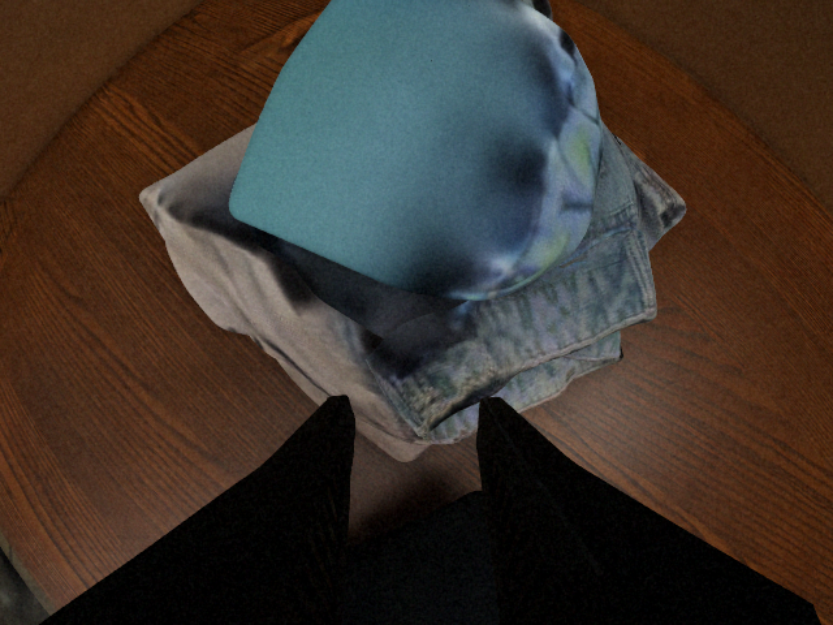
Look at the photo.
Q: What is the fingertip distance to the light blue folded clothes located at [411, 177]?
A: 115 mm B: 199 mm
A: A
Q: From the wrist cam's point of view, where is pixel [346, 99] relative to the gripper's aim, horizontally and vertically?
A: 29 mm to the left, then 69 mm up B: 29 mm to the right, then 69 mm down C: 29 mm to the right, then 69 mm up D: 29 mm to the left, then 69 mm down
A: A
Q: What's the range from the camera to pixel [556, 378]?
A: 233 mm B: 111 mm
A: A
Q: left or right to line up w/ pixel [11, 352]?
A: right B: left
A: B
Q: If the gripper were to line up with pixel [556, 378], would it shift left or right?
A: left B: right
A: B
